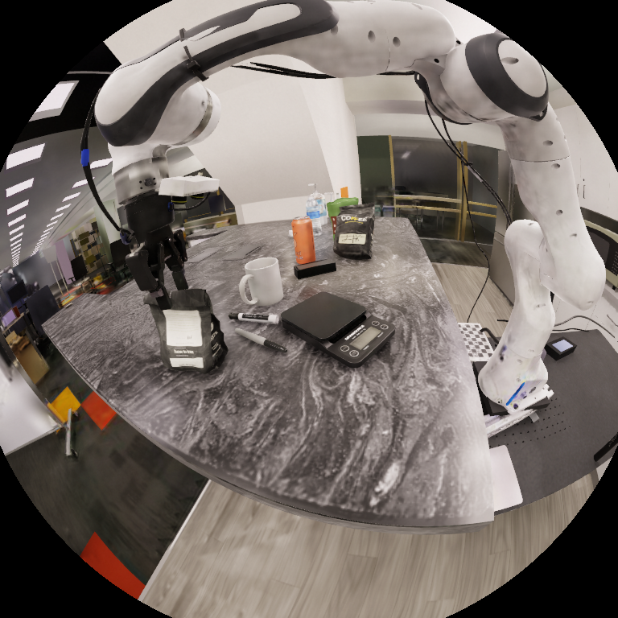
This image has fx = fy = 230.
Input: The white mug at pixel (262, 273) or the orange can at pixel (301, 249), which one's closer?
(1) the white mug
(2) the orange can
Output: 1
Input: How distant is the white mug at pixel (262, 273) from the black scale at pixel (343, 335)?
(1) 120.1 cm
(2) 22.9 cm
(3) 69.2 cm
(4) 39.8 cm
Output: 2
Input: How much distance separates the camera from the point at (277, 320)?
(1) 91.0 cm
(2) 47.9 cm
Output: 2
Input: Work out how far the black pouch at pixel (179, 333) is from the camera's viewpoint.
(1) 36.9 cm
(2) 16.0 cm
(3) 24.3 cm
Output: 1
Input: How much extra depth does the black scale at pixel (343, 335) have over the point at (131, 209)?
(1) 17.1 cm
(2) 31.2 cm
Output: 1
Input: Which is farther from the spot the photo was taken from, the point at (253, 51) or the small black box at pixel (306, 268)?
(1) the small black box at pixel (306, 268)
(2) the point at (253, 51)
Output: 1
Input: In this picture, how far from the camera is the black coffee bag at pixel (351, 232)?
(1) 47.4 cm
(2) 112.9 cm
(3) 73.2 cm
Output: 3
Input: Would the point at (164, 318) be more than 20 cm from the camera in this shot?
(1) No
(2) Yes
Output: 2
